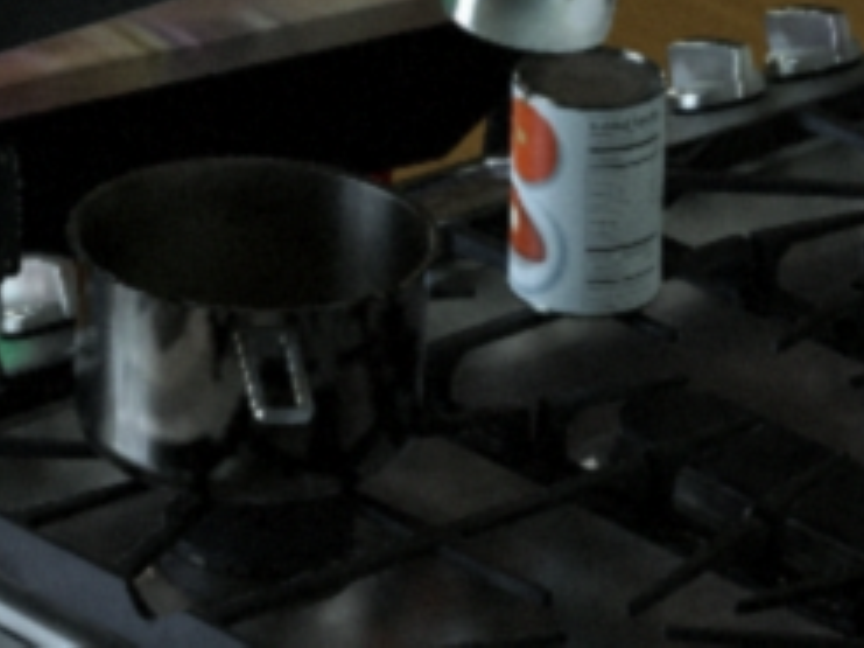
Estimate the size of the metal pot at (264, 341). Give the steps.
Actual size ≈ 15.9 cm
Edges: (77, 329), (426, 329)
Size in the image = 426 - 77 = 349 px
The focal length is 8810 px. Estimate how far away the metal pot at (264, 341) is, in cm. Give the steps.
Distance from the camera = focal length × actual size / size in the image = 8810 × 15.9 / 349 = 401.4 cm
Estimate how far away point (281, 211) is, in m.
4.11
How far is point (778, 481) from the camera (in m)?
4.16
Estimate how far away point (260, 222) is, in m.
4.11
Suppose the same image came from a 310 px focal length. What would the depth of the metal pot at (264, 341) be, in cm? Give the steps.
Distance from the camera = focal length × actual size / size in the image = 310 × 15.9 / 349 = 14.1 cm
